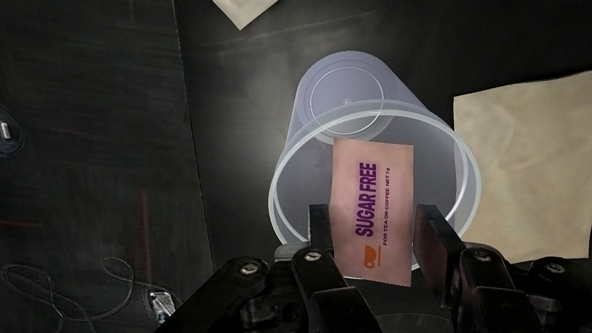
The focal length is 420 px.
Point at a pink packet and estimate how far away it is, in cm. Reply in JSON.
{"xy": [372, 191], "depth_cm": 18.0}
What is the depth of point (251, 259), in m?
0.123
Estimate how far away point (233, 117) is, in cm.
28.6
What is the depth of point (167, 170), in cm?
150.4
